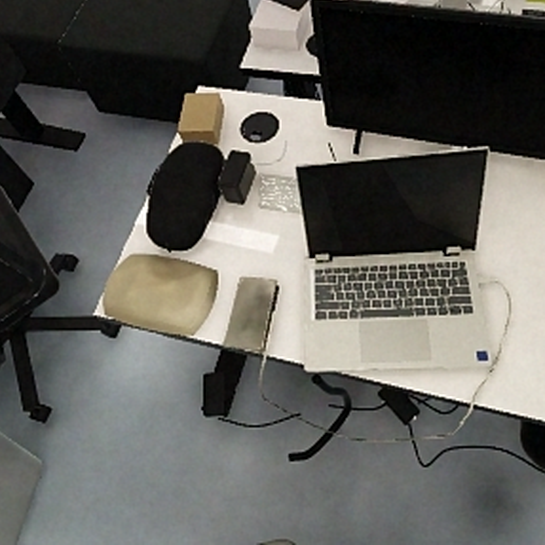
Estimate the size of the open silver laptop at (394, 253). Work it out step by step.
Physical size ≈ 36.7 cm
Edges: (392, 155), (397, 370)
Size in the image = √((397 - 392)² + (370 - 155)²) = 215 px
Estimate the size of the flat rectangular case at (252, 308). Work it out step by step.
Physical size ≈ 14.2 cm
Edges: (243, 349), (260, 277)
Size in the image = √((260 - 243)² + (349 - 277)²) = 74 px
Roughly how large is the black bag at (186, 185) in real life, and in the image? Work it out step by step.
Physical size ≈ 23.4 cm
Edges: (160, 246), (205, 142)
Size in the image = √((205 - 160)² + (246 - 142)²) = 113 px
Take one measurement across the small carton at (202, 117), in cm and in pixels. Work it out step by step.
Physical size ≈ 9.1 cm
Edges: (180, 115), (221, 120)
Size in the image = √((221 - 180)² + (120 - 115)²) = 41 px
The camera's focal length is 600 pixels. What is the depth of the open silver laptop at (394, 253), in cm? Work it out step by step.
Depth = focal length × physical size / size in the image = 600 × 36.7 / 215 = 102.4 cm
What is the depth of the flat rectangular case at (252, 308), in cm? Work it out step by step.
Depth = focal length × physical size / size in the image = 600 × 14.2 / 74 = 115.1 cm
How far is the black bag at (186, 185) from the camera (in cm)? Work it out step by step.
Depth = focal length × physical size / size in the image = 600 × 23.4 / 113 = 124.2 cm
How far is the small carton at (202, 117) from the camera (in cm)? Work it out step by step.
Depth = focal length × physical size / size in the image = 600 × 9.1 / 41 = 133.2 cm
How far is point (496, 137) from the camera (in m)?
1.156
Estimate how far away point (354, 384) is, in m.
1.828
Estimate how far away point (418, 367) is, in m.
1.026
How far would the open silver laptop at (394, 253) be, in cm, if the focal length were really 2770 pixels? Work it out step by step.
Depth = focal length × physical size / size in the image = 2770 × 36.7 / 215 = 472.8 cm
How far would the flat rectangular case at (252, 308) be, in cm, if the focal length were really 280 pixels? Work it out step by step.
Depth = focal length × physical size / size in the image = 280 × 14.2 / 74 = 53.7 cm
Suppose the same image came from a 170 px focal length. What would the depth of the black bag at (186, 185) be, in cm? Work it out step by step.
Depth = focal length × physical size / size in the image = 170 × 23.4 / 113 = 35.2 cm
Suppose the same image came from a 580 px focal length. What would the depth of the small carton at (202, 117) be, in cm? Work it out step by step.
Depth = focal length × physical size / size in the image = 580 × 9.1 / 41 = 128.7 cm
